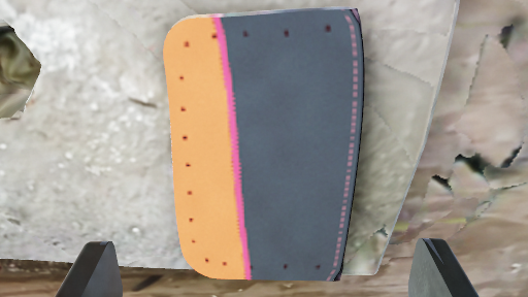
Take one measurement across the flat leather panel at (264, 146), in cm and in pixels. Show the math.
Real size ≈ 7.1 cm
Edges: (172, 151), (360, 142)
Size in pixels = √((360 − 172)² + (151 − 142)²) = 188 px
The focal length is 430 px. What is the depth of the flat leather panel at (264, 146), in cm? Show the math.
Depth = focal length × real size / size in pixels = 430 × 7.1 / 188 = 16.2 cm
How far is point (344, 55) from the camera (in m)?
0.142
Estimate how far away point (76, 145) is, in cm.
16.7
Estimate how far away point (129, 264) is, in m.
0.194
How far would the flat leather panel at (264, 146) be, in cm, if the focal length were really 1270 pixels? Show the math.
Depth = focal length × real size / size in pixels = 1270 × 7.1 / 188 = 48.0 cm
